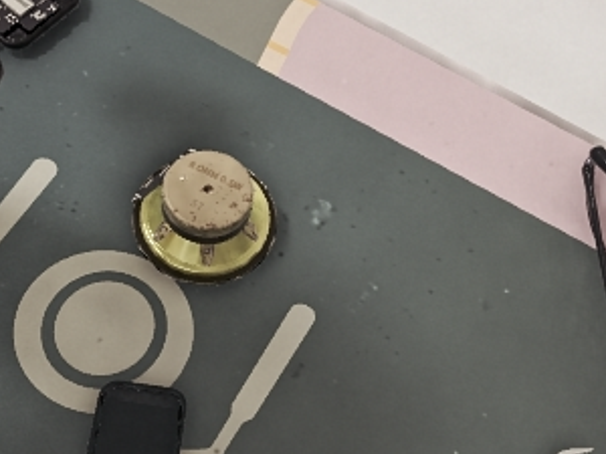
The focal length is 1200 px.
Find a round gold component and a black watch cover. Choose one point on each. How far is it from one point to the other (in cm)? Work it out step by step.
Round gold component: pixel (241, 231), depth ≈ 48.4 cm
Black watch cover: pixel (150, 414), depth ≈ 45.6 cm
Gap in the image plane ≈ 7.7 cm
Depth gap = 48.4 - 45.6 = 2.8 cm
Distance = √(gap in the image plane² + depth gap²) = √(7.7² + 2.8²) = 8.2 cm
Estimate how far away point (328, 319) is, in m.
0.49
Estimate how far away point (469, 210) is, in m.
0.52
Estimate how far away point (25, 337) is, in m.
0.47
